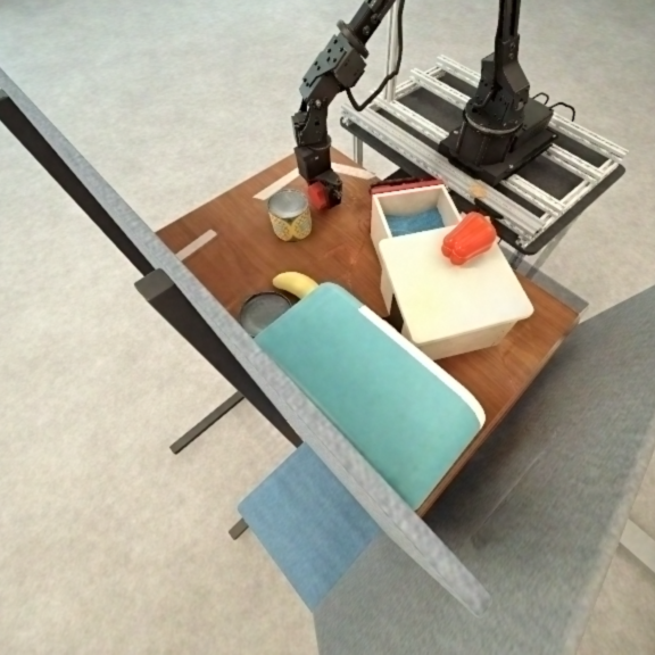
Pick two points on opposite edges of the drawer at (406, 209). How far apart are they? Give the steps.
True size: about 13.3 cm
Edge pixels: (368, 228), (446, 191)
Size in pixels = sqrt((446 - 368)^2 + (228 - 191)^2) = 86 px
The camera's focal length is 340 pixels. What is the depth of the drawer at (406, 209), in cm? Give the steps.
Depth = focal length * true size / size in pixels = 340 * 13.3 / 86 = 52.6 cm
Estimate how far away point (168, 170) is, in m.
1.642
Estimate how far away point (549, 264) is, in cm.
140.3
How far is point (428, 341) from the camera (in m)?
0.375
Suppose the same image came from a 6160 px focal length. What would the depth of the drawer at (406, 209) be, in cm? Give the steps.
Depth = focal length * true size / size in pixels = 6160 * 13.3 / 86 = 952.7 cm
